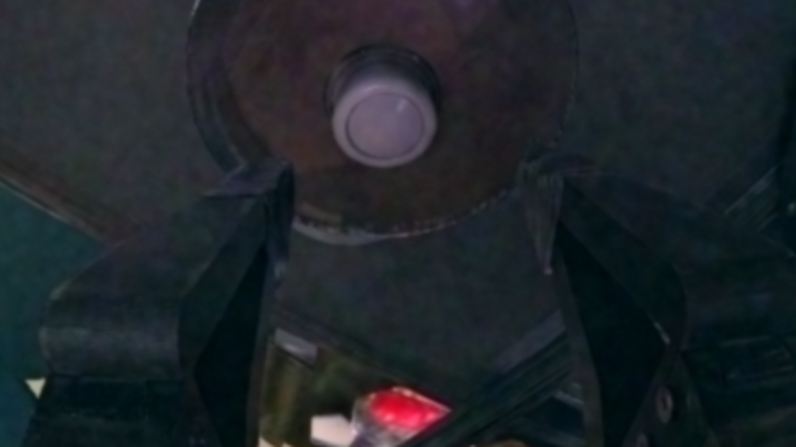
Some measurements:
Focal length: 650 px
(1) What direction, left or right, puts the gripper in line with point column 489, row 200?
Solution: right
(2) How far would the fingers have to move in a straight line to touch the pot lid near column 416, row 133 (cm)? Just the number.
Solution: 2
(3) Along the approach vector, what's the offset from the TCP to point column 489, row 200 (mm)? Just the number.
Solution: 36
